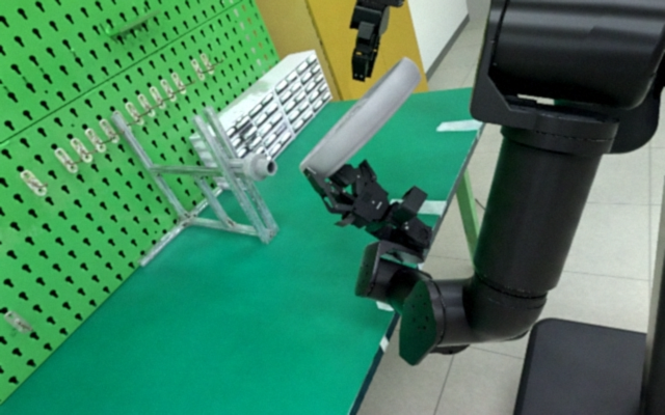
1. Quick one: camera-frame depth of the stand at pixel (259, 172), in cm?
roughly 101.1 cm
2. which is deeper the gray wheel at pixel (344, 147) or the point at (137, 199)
the point at (137, 199)
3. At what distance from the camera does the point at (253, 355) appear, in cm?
roughly 90.8 cm
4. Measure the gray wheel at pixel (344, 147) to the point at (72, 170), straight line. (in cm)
roughly 87.0 cm
